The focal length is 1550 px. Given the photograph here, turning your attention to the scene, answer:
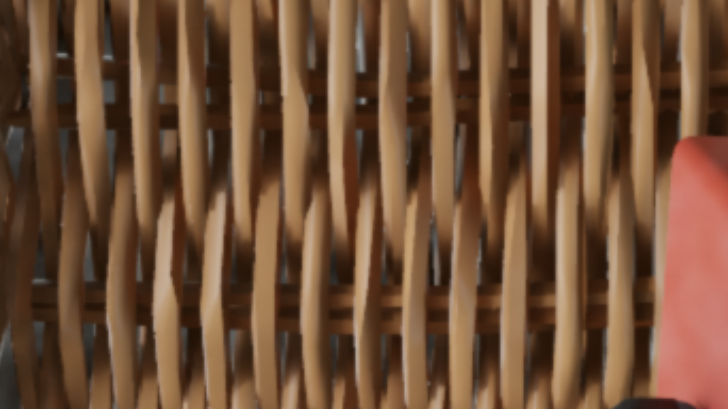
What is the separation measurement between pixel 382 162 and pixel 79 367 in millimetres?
42

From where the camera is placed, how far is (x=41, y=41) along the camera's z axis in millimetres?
171

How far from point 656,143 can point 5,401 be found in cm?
12.1

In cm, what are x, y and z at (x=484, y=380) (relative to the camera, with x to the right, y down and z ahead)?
(1.4, 2.0, 17.6)

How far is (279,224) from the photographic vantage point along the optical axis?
0.175 m

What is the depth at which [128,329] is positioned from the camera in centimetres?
17.6

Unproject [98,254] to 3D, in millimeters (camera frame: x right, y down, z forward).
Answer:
(-30, 6, 179)

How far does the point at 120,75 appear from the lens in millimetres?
176

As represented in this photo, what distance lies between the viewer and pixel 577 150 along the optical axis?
0.171 m

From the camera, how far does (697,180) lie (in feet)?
0.407

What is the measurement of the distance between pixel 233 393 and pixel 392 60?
4.3 centimetres

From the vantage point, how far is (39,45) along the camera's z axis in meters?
0.171

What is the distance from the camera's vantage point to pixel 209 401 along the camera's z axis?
0.587 feet

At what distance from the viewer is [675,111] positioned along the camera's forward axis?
17.1 centimetres

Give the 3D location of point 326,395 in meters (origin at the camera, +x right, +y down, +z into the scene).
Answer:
(-0.004, 0.022, 0.178)
